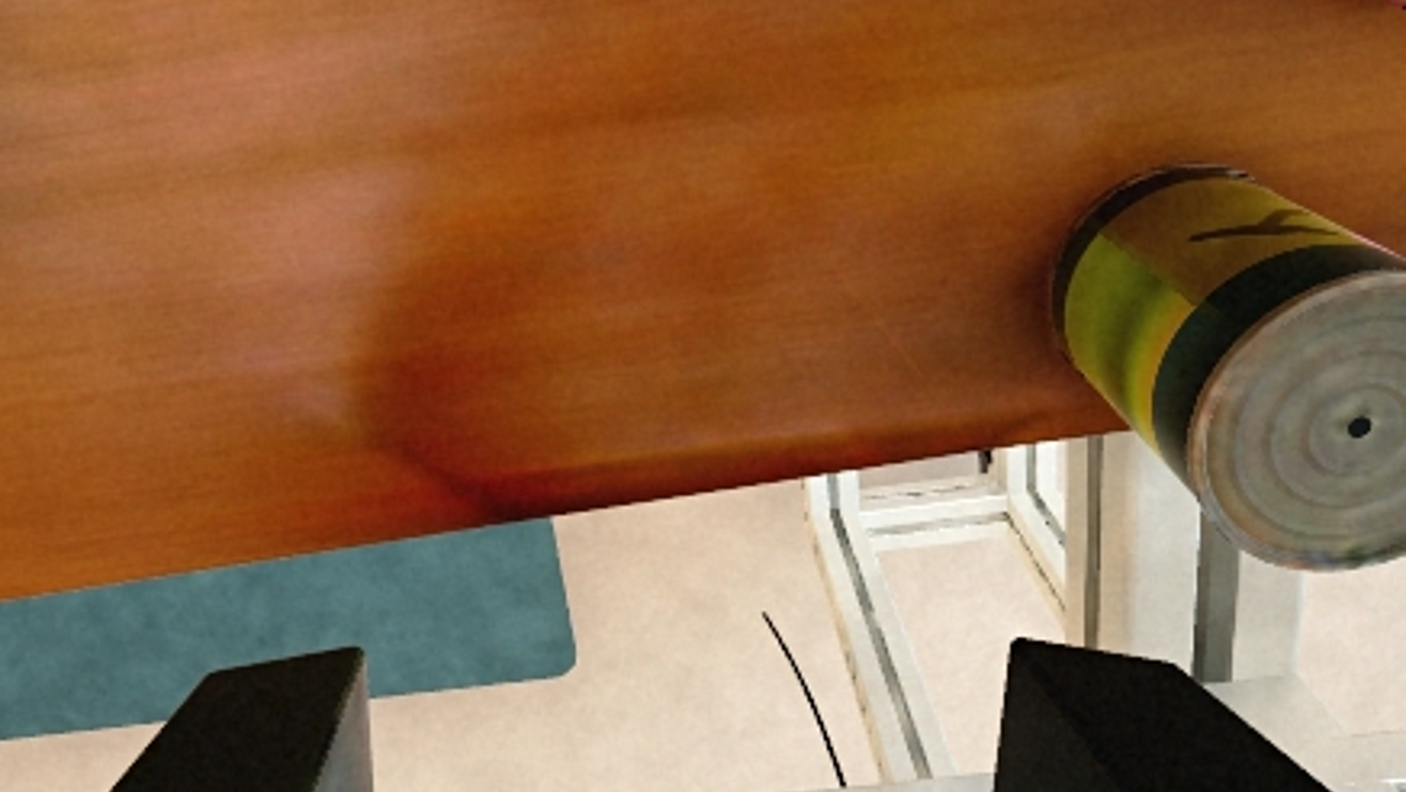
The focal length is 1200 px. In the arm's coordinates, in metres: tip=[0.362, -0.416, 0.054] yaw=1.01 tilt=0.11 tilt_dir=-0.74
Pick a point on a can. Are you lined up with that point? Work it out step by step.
Can: at (1307, 436)
Going straight down, the gripper lands at: (643, 281)
Gap right in the image ≈ 0.085 m
Gap up in the image ≈ -0.001 m
Image right, in the arm's axes = (cos(yaw), sin(yaw)) = (cos(1.01), sin(1.01)) = (0.532, 0.847)
Image up, in the arm's axes = (-sin(yaw), cos(yaw)) = (-0.847, 0.532)
Move = gap right · image right + gap up · image up = 0.085 · (0.532, 0.847) + (-0.001) · (-0.847, 0.532) = (0.046, 0.071) m
Target = tip + move = (0.362, -0.416) + (0.046, 0.071) = (0.408, -0.345) m
Length of the move = √(0.046² + 0.071²) = 0.085 m
Lined up (within 0.02 m)? 0.085 ≥ 0.02, so no
